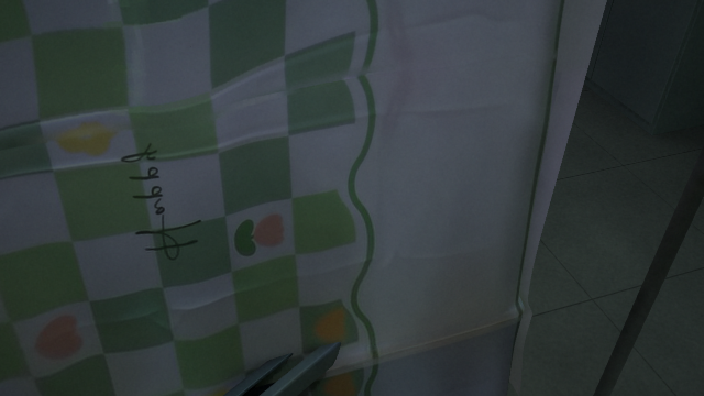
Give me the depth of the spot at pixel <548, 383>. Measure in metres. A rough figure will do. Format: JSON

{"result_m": 1.8}

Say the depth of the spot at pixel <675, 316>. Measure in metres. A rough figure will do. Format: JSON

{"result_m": 2.0}

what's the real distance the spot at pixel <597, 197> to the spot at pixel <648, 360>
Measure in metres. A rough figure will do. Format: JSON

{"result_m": 0.8}

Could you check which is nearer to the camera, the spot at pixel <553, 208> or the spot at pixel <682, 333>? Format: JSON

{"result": "spot at pixel <682, 333>"}

